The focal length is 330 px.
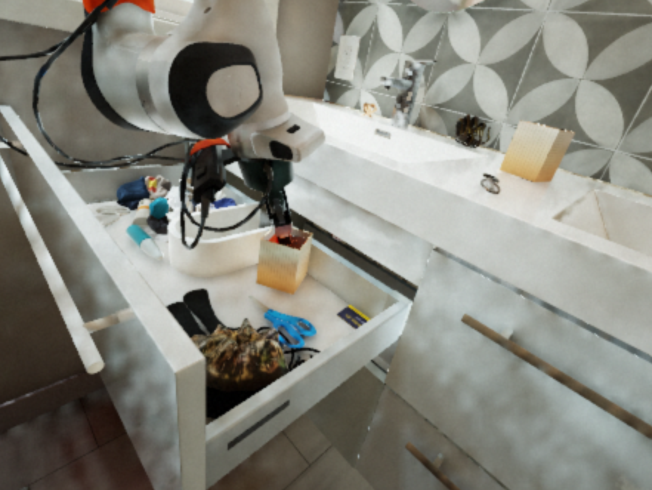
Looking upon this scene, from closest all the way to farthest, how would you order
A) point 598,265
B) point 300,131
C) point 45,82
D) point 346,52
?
point 598,265, point 300,131, point 45,82, point 346,52

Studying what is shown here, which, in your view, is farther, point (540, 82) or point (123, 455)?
point (123, 455)

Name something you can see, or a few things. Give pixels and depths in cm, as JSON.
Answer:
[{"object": "open drawer", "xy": [126, 310], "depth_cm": 24.9}, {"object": "wooden box", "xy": [531, 147], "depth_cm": 50.7}, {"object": "small teal bottle", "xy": [136, 234], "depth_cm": 62.2}]

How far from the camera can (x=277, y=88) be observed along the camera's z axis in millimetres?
402

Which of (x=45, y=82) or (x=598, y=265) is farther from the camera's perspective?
(x=45, y=82)

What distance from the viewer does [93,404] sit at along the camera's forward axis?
3.275 feet

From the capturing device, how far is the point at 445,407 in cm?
43.9

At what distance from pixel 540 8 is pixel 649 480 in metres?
0.809

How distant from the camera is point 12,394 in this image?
0.886 m

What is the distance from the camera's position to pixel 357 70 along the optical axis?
1.011 m

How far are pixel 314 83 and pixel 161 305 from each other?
1.019 metres

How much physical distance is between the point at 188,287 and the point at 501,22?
2.798ft

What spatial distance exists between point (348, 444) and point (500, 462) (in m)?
0.295

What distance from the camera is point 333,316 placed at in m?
0.547

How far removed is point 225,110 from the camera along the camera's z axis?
33.0cm

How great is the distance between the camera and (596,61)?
61.4 cm

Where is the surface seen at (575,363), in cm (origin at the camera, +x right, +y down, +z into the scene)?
(24.6, 11.6, 31.7)

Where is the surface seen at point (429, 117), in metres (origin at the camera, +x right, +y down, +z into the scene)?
(0.283, -0.346, 0.879)
